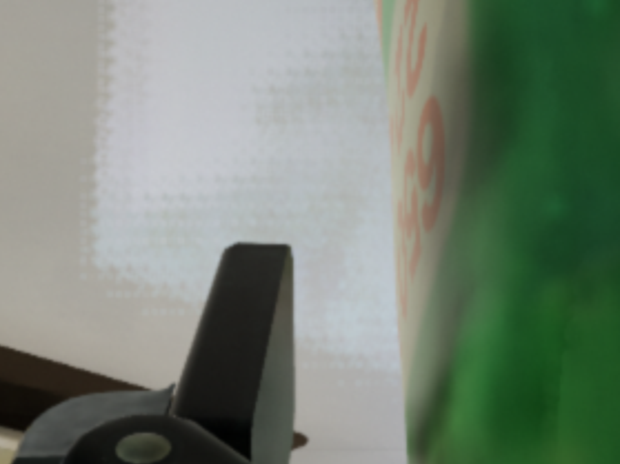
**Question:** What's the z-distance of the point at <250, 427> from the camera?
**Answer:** 4.7 inches

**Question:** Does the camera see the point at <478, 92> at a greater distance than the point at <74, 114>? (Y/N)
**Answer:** N

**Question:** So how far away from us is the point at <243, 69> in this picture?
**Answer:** 12.0 inches

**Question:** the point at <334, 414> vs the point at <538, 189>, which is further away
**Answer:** the point at <334, 414>

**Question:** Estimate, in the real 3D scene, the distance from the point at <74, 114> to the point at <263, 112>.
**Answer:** 1.6 inches

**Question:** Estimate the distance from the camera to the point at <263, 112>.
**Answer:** 12.6 inches

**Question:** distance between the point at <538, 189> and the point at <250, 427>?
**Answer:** 1.5 inches

